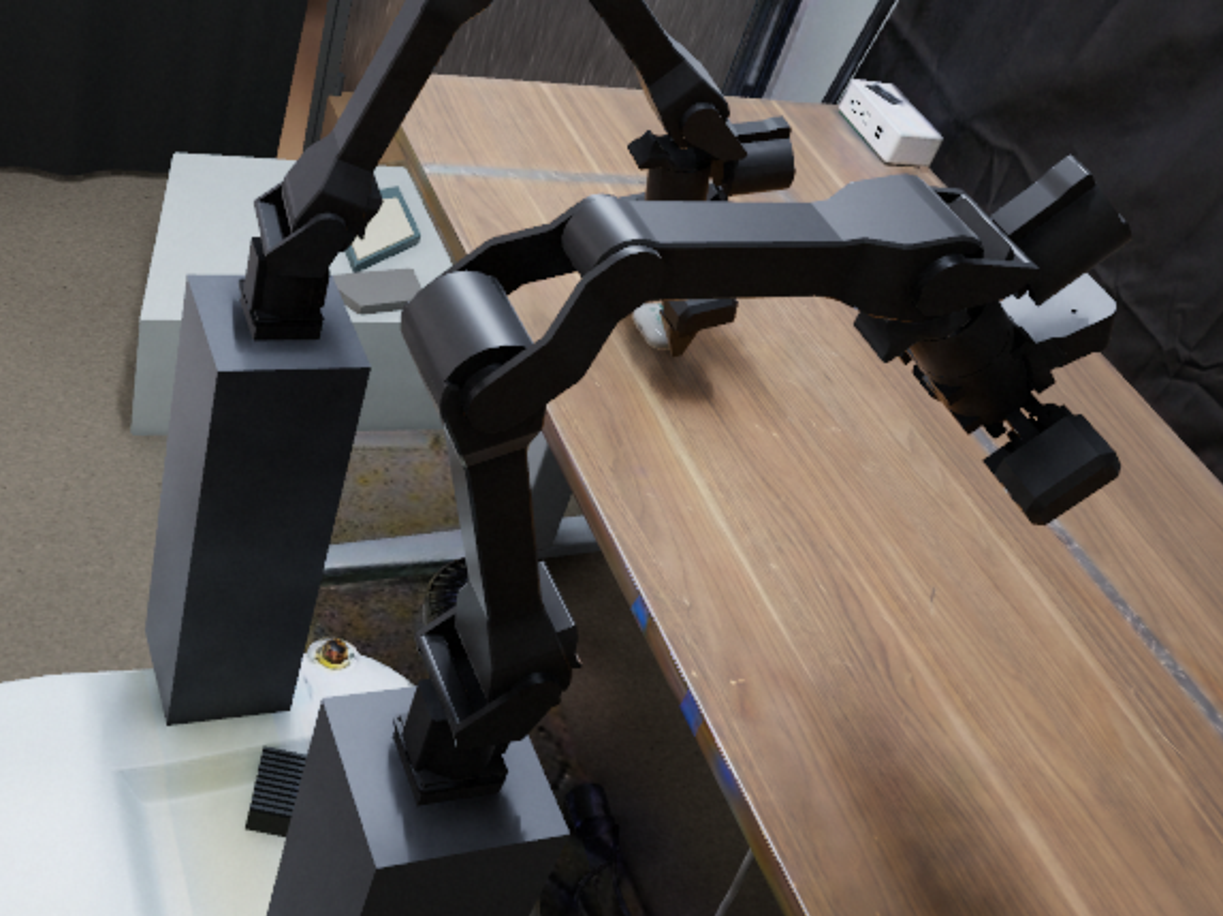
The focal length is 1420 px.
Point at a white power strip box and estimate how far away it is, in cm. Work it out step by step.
Position in the image: (876, 103)
Edge pixels: (850, 81), (926, 166)
Size in pixels = sqrt((926 - 850)^2 + (166 - 81)^2) = 114 px
Physical size: about 15.9 cm
Distance from the camera = focal length * physical size / size in pixels = 1420 * 15.9 / 114 = 198.1 cm
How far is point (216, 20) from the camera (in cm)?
276.6
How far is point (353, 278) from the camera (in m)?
2.431
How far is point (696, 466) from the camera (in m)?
1.298
